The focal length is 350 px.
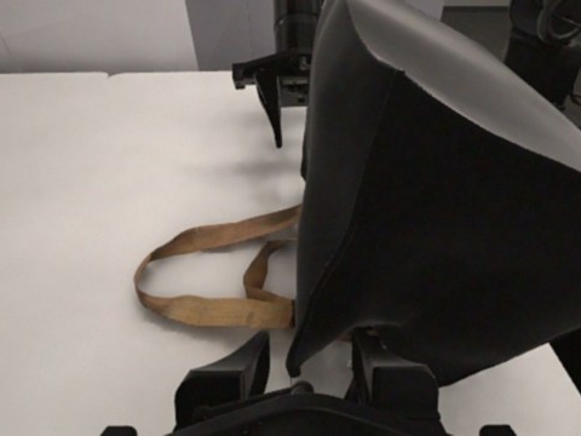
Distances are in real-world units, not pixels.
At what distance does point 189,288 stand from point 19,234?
210mm

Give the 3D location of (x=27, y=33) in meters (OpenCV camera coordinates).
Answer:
(-0.519, -0.366, 0.739)

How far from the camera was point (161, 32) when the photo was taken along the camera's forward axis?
73.8cm

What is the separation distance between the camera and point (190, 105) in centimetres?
62.9

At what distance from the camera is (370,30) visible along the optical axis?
139mm

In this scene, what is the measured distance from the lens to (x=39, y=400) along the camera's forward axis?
0.859 ft

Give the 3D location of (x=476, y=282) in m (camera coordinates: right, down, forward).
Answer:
(0.084, 0.029, 0.152)

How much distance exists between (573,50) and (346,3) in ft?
1.557

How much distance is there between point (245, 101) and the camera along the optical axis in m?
0.638

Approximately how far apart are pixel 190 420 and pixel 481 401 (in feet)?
0.689

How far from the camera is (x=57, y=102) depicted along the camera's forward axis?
655 mm

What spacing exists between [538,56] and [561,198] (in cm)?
47.4

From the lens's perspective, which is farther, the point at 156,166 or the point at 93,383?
the point at 156,166

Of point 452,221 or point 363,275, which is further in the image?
point 363,275

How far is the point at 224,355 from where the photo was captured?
0.278m

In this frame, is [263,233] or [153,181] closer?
[263,233]

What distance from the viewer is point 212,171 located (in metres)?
0.472
